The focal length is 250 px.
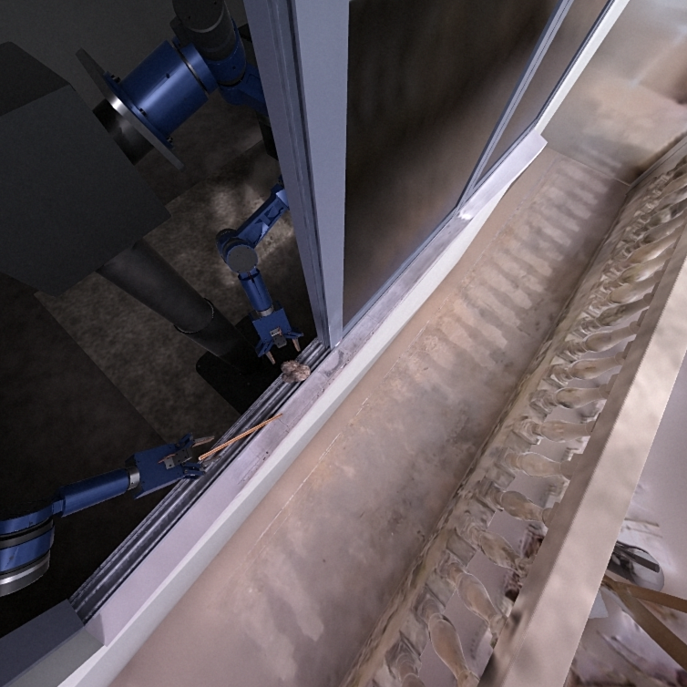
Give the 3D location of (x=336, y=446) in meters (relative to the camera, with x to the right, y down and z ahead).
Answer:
(-0.043, 0.689, 1.702)

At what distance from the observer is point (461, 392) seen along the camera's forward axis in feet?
6.02

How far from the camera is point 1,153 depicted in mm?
364

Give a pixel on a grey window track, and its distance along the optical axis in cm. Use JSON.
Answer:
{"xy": [113, 569], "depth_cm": 65.1}

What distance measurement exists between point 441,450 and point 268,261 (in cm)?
201.4

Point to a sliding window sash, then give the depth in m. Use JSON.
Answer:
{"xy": [273, 97], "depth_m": 0.230}

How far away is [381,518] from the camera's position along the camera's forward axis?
5.138ft

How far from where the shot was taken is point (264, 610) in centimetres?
141.5

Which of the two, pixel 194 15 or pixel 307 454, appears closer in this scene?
pixel 194 15

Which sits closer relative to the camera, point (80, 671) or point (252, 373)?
point (80, 671)

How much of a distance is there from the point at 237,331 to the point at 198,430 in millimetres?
982

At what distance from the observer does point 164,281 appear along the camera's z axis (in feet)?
2.34

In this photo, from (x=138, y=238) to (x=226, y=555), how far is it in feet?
5.74

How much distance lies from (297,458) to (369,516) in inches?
22.10

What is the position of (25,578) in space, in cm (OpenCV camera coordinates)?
(-46.4, 34.3, 37.8)

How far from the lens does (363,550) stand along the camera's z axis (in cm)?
151.1

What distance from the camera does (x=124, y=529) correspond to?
5.090 ft

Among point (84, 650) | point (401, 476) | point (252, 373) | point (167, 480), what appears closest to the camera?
point (167, 480)

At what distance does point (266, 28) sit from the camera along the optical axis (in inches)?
7.39
